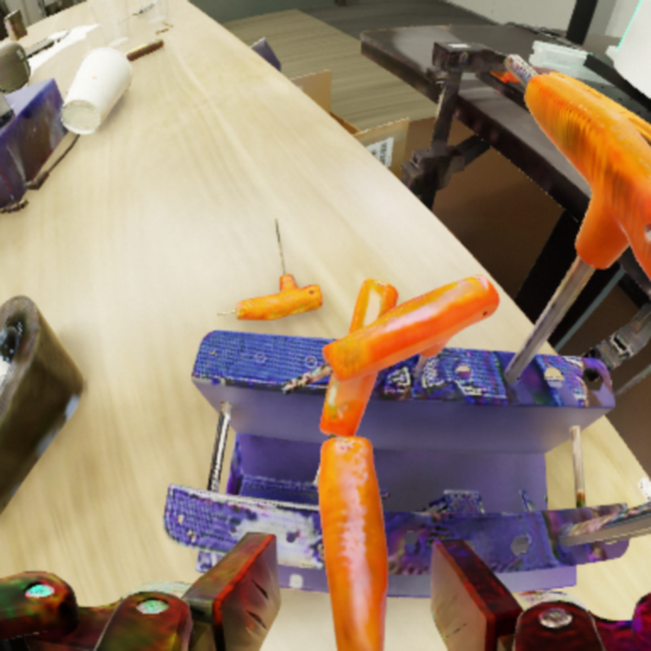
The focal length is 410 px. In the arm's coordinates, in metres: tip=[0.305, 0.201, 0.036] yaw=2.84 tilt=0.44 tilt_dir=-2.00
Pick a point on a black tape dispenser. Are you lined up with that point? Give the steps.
Black tape dispenser: pixel (29, 414)
Spot straight below the gripper: (355, 570)
Error right in the image: about -0.198 m
Error up in the image: about 0.055 m
Image right, in the arm's axes = (cos(yaw), sin(yaw)) = (cos(2.84), sin(2.84)) = (-0.955, 0.297)
Image up, in the arm's axes = (-sin(yaw), cos(yaw)) = (-0.297, -0.955)
Move = error right * image right + error up * image up = -0.198 * (-0.955, 0.297) + 0.055 * (-0.297, -0.955) = (0.173, -0.111) m
Target = tip + move = (0.305, 0.201) + (0.173, -0.111) = (0.478, 0.090) m
Length of the move = sqrt(0.173^2 + (-0.111)^2) = 0.206 m
Lined up (within 0.02 m)? 0.206 >= 0.02, so no
